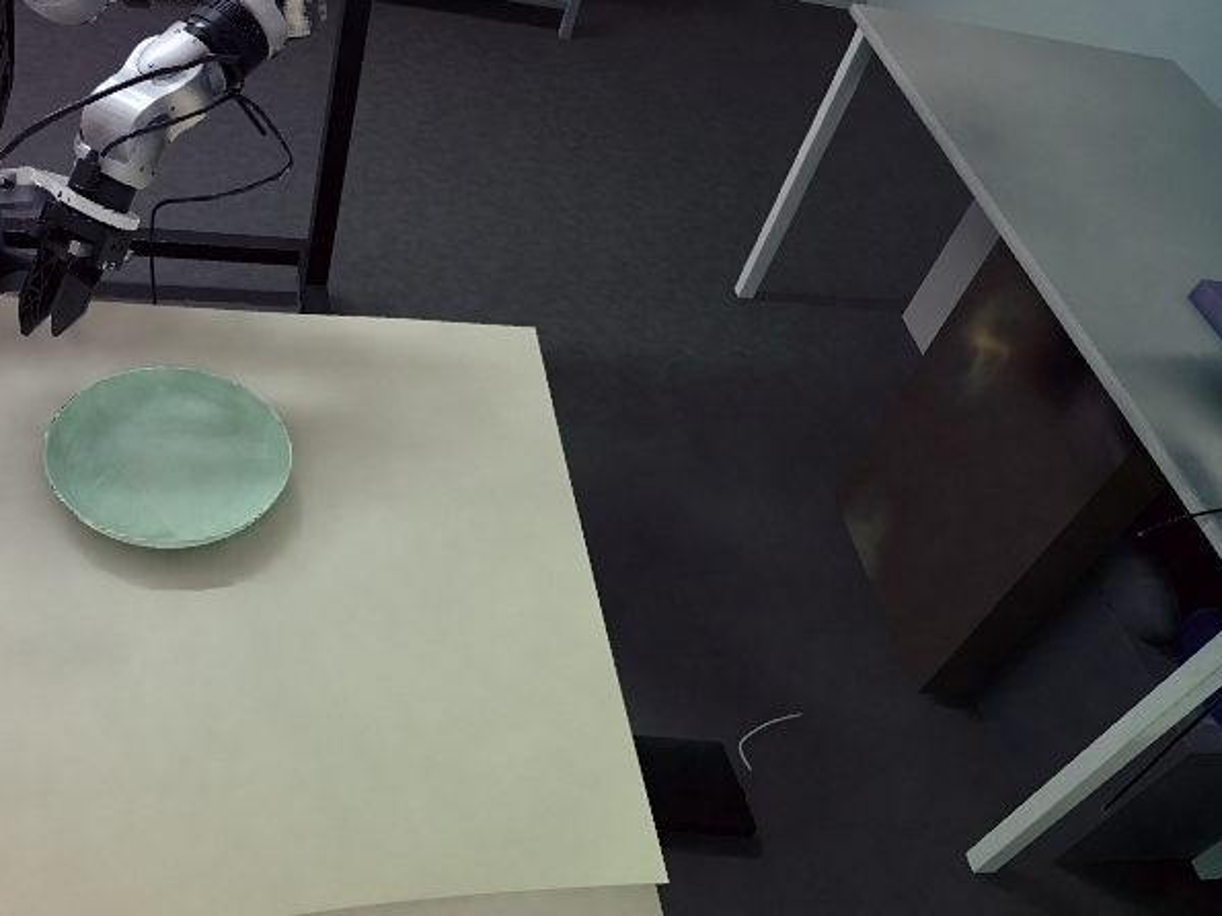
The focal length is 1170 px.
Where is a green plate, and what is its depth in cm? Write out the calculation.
Position in the image: (198, 442)
Endpoints: (43, 458), (291, 458)
Apparent size = 291 - 43 = 248 px
Real size ≈ 19.1 cm
Depth = focal length · real size / apparent size = 1170 · 19.1 / 248 = 90.1 cm
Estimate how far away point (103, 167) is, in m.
0.870
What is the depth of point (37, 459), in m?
0.932
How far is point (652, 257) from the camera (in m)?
2.719
